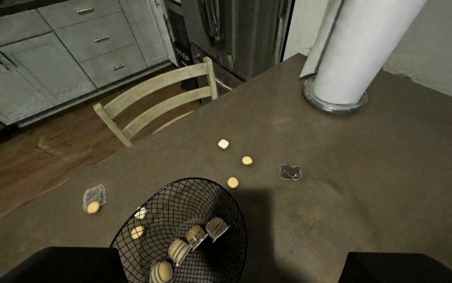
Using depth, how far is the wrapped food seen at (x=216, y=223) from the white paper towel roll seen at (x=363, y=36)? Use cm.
47.1 centimeters
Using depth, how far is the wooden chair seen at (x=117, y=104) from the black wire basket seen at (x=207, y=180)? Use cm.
48.5 centimeters
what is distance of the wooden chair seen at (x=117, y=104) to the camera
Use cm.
59.1 centimeters
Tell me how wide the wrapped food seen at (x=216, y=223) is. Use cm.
3.5 centimeters
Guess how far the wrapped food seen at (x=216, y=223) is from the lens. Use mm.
323 millimeters
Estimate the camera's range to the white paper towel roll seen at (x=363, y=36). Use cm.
36.3 centimeters
